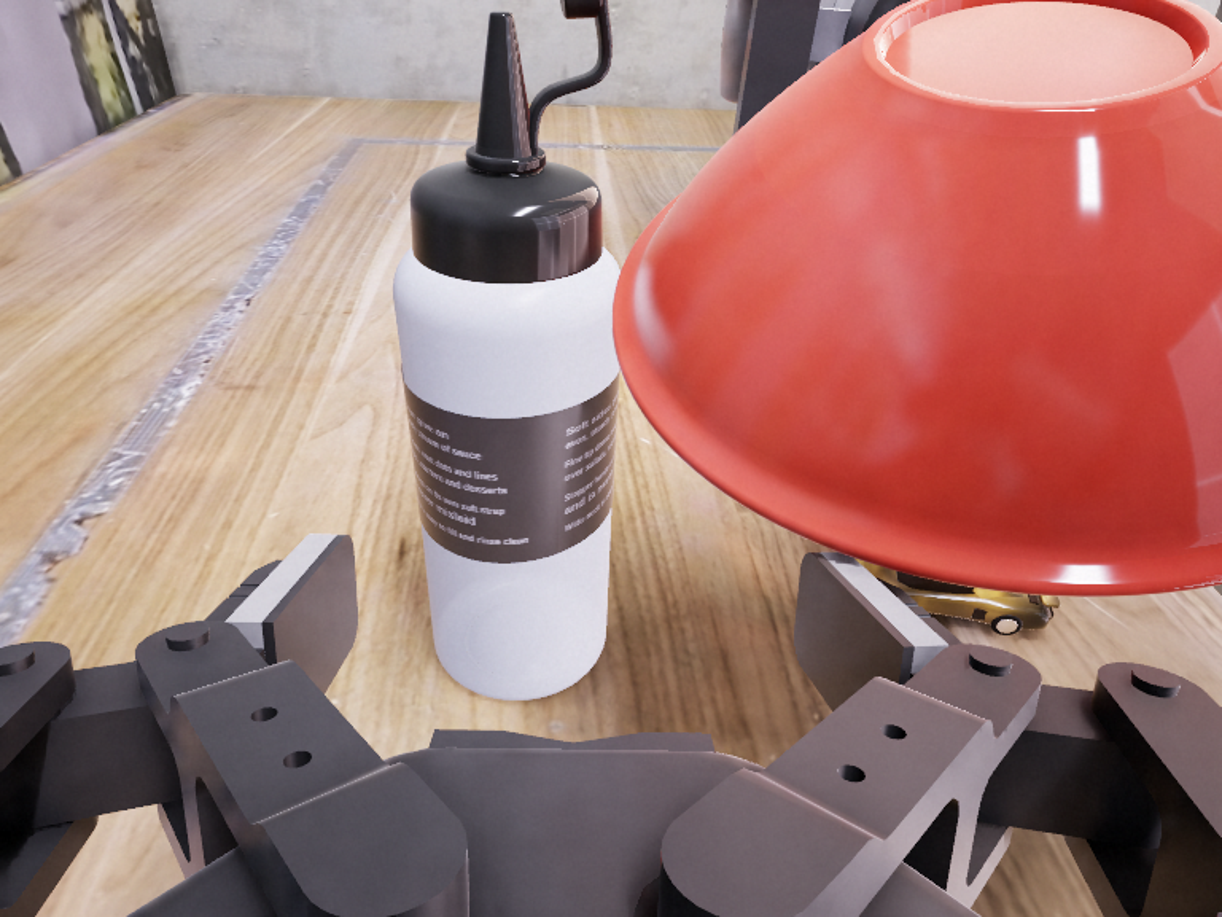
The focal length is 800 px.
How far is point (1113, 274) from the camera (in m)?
0.121
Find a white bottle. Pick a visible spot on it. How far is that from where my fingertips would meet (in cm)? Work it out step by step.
Where the fingertips would meet: at (581, 575), depth ≈ 15.5 cm
White bottle: at (502, 597), depth ≈ 23.6 cm
Ahead = object depth − fingertip depth = 23.6 − 15.5 = 8.1 cm
Right of the fingertips ≈ -2.6 cm
Down from the fingertips ≈ 1.8 cm
Straight-line distance = √(ahead² + right² + down²) = √(8.1² + (-2.6)² + 1.8²) = 8.7 cm
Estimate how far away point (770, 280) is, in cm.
14.5
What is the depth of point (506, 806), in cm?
7.7
